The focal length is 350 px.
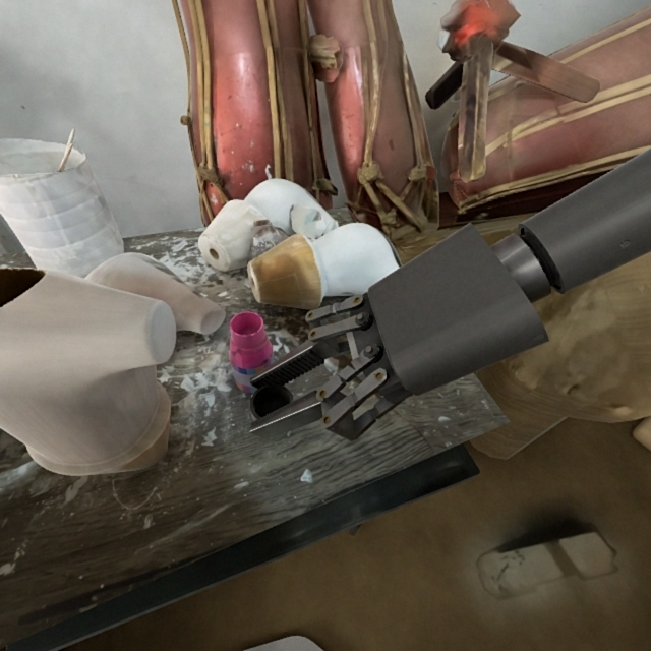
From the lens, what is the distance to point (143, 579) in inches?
9.49

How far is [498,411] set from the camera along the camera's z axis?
345 mm

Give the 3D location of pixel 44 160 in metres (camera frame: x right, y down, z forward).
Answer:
(-0.317, -0.186, 0.398)

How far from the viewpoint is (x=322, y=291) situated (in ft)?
1.24

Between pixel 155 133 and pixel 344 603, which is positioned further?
pixel 344 603

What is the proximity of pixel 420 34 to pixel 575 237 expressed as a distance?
2.866ft

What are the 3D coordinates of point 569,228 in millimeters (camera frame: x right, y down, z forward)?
(126, -50, 182)

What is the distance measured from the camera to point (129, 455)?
0.23m

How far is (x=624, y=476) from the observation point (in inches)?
41.90

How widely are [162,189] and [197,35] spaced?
35.1 cm

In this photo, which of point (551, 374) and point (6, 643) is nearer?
point (6, 643)

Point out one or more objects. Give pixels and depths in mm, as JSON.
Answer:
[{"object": "long red cylinder", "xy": [368, 89], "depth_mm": 589}, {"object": "white molded form", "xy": [62, 338], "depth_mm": 157}]

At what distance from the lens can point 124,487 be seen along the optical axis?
11.00 inches

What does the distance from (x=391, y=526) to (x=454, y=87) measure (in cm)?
102.1

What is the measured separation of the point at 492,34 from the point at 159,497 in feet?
2.37

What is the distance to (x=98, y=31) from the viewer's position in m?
0.57

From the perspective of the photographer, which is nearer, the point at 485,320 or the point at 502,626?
the point at 485,320

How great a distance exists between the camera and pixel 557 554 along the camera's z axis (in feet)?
3.00
